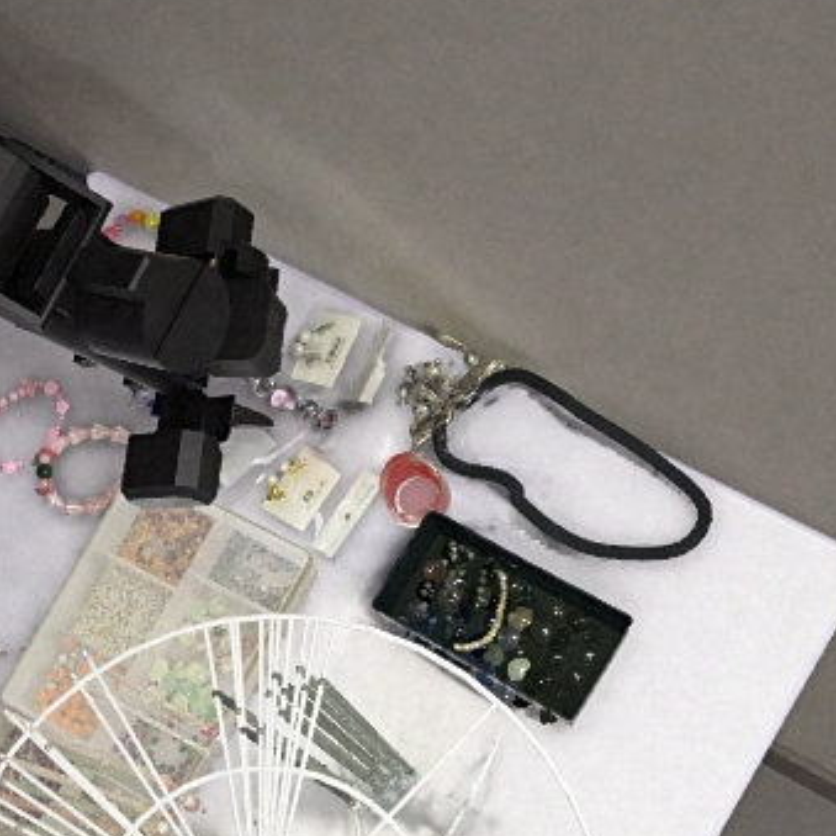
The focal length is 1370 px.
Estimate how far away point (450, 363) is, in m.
0.894
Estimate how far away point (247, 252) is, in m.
0.759
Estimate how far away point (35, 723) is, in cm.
54.8
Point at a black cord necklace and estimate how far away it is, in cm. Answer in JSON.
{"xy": [435, 420], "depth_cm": 87.1}
